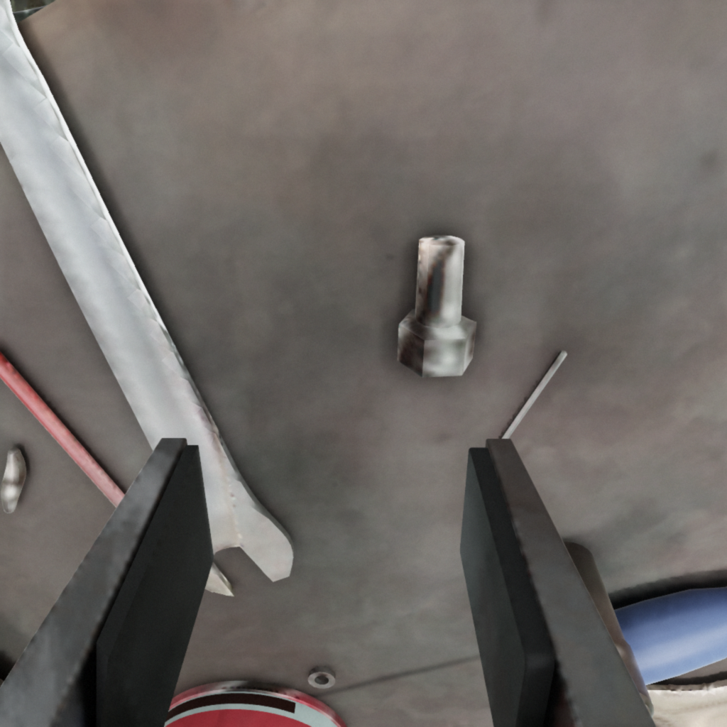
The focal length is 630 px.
**Question:** How far away does the silver open end wrench located at 136,316 sit from the point where this was shot?
**Answer:** 0.14 metres

**Question:** Quick one: depth of the small nail located at 513,422?
**Answer:** 0.15 metres

**Question:** How far back from the lens is the short silver bolt located at 438,336?
**Answer:** 0.13 metres

**Question:** What is the distance between the thin red rod located at 116,495 and the spot at pixel 477,670, measured point to point?
**Answer:** 0.13 metres

**Question:** Depth estimate for the thin red rod located at 116,495, please.
**Answer:** 0.17 metres

**Question:** Need depth of the spot at pixel 35,435 from the camera.
**Answer:** 0.16 metres

